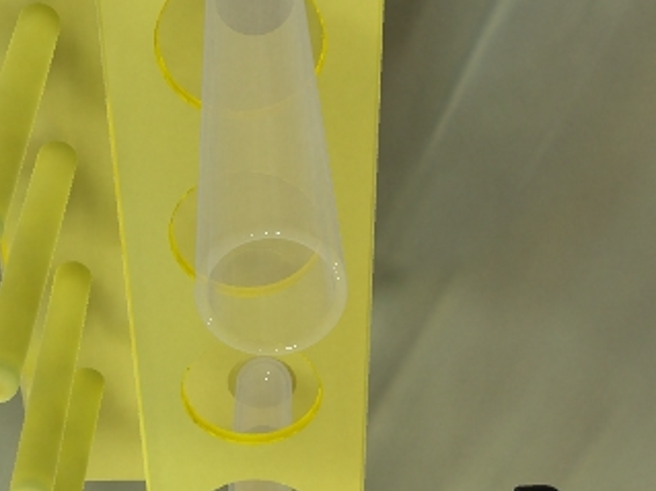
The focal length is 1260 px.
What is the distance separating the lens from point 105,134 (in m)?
0.264

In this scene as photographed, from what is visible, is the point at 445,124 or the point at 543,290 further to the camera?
the point at 543,290

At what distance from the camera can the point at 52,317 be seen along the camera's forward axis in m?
0.267

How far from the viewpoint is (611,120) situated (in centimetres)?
27.9

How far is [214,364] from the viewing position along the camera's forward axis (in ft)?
0.992

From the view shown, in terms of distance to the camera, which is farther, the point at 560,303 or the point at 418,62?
the point at 560,303

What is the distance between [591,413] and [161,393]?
15.8cm

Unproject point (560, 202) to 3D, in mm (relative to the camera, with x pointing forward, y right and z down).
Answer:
(291, 53, -10)

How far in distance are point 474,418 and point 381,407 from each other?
2.5 centimetres

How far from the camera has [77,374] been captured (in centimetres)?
30.0

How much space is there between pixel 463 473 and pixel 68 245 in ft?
0.421

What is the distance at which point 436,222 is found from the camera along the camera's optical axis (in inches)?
11.54

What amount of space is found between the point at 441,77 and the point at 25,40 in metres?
0.089

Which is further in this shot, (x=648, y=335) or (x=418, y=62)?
(x=648, y=335)

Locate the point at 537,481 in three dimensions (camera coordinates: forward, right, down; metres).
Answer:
(0.344, 0.057, 0.064)

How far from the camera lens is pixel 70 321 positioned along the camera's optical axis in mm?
267

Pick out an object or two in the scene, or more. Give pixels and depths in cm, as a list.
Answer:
- clear test tube (251, 198): 11.2 cm

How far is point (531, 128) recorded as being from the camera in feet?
0.917
